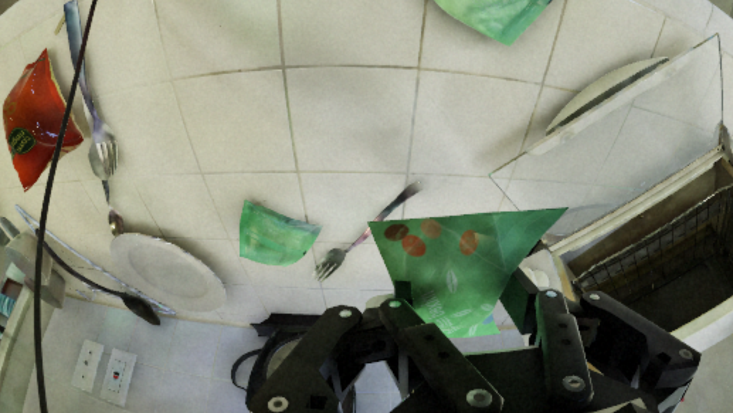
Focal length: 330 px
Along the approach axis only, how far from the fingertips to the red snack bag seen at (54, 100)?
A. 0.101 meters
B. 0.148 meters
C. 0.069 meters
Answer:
C
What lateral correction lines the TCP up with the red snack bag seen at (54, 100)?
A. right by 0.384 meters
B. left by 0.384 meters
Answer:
B
